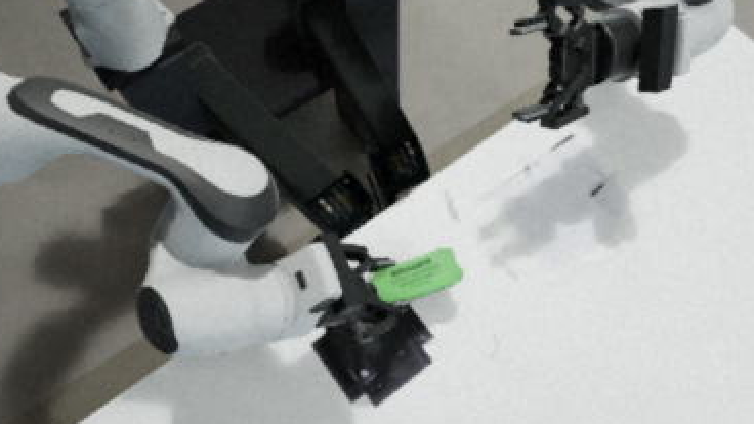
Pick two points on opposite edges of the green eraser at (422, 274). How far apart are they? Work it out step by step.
Physical span ≈ 11.7 cm
Edges: (377, 292), (456, 262)
Span in the image = √((456 - 377)² + (292 - 262)²) = 85 px
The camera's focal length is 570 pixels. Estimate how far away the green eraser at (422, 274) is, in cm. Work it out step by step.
Distance from the camera = focal length · physical span / span in the image = 570 · 11.7 / 85 = 78.5 cm
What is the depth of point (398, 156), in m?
1.159
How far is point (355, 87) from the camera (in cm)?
119.4
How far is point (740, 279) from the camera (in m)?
0.828
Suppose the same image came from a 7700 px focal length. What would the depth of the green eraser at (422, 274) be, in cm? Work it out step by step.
Distance from the camera = focal length · physical span / span in the image = 7700 · 11.7 / 85 = 1059.9 cm
